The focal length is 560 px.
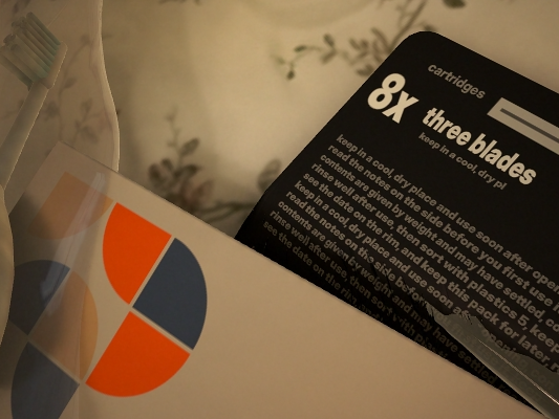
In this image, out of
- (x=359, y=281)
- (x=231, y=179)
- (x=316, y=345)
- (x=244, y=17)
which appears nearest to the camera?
(x=316, y=345)

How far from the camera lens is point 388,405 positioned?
0.344ft

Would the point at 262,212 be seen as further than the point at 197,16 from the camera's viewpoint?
No

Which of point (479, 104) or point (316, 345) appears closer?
point (316, 345)

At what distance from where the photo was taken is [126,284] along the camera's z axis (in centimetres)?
12.9

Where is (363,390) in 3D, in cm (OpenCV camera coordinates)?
(1.6, 3.4, 10.7)

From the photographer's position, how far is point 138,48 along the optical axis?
225 mm

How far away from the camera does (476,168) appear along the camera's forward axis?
145mm

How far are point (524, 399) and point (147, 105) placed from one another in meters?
0.157

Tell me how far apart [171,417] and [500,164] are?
98 millimetres

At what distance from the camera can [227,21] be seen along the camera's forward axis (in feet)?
0.735

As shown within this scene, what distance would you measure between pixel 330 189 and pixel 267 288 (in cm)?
4.6

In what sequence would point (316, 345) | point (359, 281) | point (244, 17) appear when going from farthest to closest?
1. point (244, 17)
2. point (359, 281)
3. point (316, 345)

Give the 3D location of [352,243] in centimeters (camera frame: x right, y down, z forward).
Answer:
(1.9, 0.9, 14.8)

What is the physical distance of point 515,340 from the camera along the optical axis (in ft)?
0.421

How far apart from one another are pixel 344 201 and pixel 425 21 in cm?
8.3

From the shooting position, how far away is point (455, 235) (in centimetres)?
14.0

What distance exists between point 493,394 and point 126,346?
75 mm

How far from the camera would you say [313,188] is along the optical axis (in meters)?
0.158

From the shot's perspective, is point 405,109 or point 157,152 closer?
point 405,109

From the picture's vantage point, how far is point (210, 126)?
0.663 ft

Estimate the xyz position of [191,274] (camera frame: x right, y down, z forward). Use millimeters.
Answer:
(-20, 15, 125)
